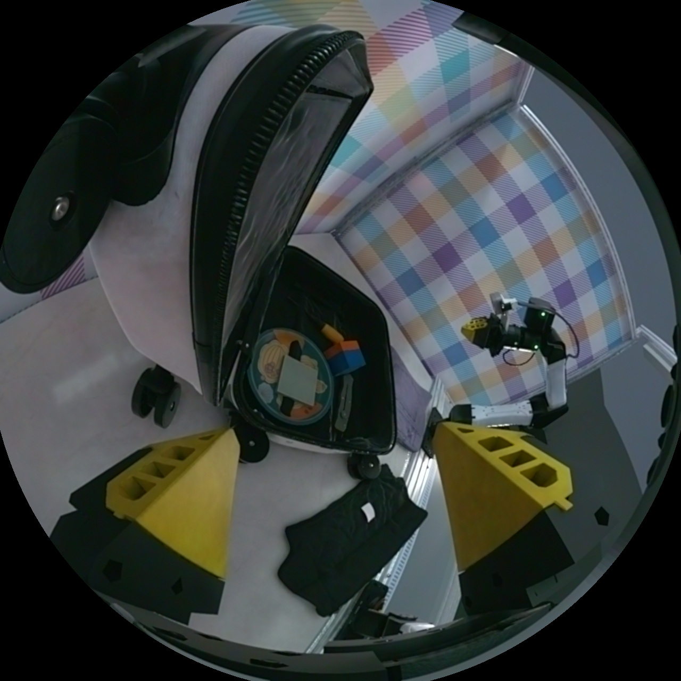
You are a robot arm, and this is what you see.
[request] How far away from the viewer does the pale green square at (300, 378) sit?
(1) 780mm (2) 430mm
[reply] 2
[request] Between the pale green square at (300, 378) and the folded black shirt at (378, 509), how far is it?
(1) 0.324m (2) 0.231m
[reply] 1
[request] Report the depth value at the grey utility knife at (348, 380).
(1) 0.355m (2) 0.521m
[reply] 2
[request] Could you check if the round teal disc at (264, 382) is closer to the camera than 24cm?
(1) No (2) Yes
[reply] 1
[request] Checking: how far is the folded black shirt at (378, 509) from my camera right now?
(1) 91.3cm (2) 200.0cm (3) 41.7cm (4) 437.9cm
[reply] 3
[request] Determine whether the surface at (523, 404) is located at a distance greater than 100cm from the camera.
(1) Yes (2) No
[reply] 2
